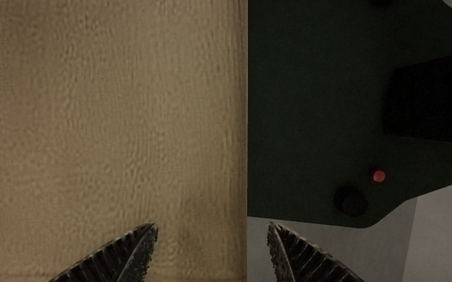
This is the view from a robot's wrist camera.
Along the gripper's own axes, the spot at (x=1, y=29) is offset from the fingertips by 0.091 metres to the left, 0.073 metres up and 0.040 metres forward.
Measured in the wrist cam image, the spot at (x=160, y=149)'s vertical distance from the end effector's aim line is 0.027 metres up.
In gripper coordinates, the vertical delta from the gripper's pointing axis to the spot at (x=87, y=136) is 0.032 metres up.
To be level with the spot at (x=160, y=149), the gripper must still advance 0.017 metres.
